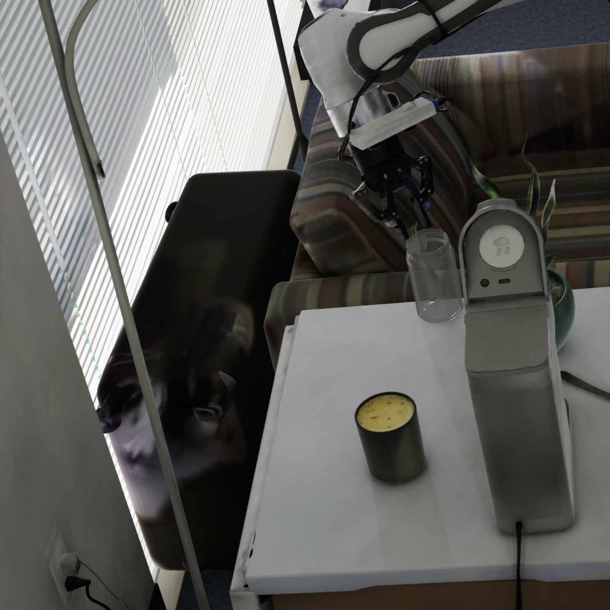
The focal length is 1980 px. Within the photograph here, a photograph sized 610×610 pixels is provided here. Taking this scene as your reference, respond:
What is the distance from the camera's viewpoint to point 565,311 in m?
2.925

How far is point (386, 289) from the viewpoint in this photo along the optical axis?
327.2 cm

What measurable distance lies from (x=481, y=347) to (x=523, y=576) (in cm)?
33.5

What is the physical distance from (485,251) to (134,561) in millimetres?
1143

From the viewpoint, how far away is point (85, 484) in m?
3.288

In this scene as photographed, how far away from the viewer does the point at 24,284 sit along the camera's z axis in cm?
308.5

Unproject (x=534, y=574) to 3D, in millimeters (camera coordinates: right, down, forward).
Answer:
(309, 363, 2666)

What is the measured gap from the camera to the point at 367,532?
2.765m

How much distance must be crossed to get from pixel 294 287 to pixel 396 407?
22.56 inches

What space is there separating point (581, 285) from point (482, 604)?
2.220 ft

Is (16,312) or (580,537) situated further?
(16,312)

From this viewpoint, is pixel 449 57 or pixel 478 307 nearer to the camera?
pixel 478 307

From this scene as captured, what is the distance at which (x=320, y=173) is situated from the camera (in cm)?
337.3

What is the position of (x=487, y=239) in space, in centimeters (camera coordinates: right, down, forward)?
(24.6, -8.7, 265.9)

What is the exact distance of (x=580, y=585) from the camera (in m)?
2.677

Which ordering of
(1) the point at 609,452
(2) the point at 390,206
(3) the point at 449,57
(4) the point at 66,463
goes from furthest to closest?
(3) the point at 449,57, (4) the point at 66,463, (2) the point at 390,206, (1) the point at 609,452

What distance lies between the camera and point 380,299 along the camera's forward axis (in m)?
3.258
